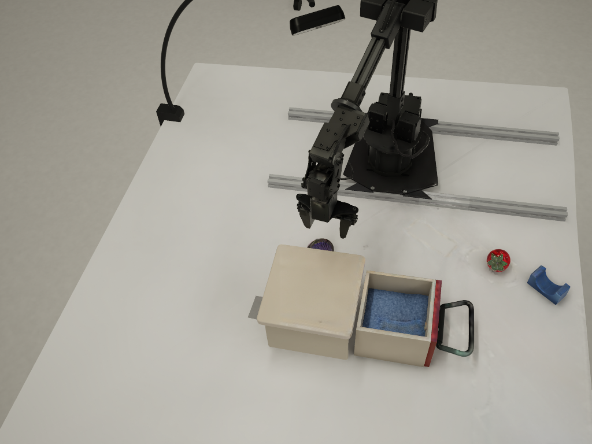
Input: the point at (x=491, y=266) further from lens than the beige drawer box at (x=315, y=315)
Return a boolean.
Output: true
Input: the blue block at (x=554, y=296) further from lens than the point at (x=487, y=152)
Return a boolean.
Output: false
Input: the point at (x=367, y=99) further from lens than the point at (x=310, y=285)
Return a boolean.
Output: true
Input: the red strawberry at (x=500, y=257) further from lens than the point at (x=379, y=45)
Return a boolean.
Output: true
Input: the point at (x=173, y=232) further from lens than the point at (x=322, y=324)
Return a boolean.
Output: true
